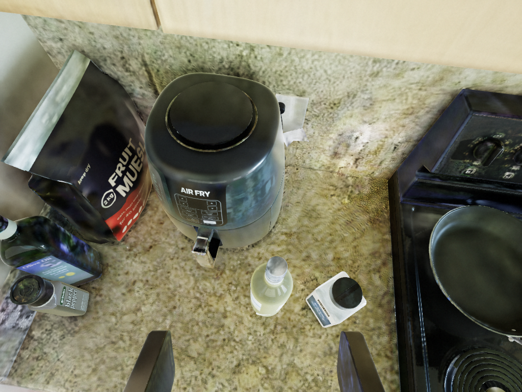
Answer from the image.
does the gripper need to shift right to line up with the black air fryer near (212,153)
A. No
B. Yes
A. No
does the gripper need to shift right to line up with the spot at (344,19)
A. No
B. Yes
B. Yes
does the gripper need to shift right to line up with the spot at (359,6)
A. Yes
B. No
A. Yes
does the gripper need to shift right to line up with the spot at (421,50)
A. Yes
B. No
A. Yes
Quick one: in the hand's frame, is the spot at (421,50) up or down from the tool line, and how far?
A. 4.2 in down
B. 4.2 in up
B. 4.2 in up
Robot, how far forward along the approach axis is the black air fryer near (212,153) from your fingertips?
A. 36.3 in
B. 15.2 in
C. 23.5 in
B. 15.2 in
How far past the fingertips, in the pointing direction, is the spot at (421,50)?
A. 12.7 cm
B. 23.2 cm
A. 12.7 cm
